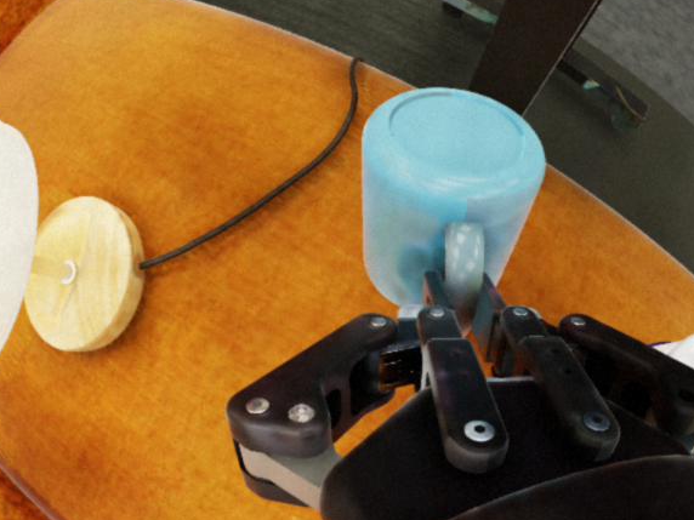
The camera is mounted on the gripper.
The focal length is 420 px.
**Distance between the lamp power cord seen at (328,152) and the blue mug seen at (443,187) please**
18.4 cm

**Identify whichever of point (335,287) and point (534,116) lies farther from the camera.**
point (534,116)

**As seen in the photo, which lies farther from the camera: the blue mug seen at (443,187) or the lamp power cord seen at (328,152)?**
the lamp power cord

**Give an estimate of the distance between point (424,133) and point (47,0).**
62.9 cm

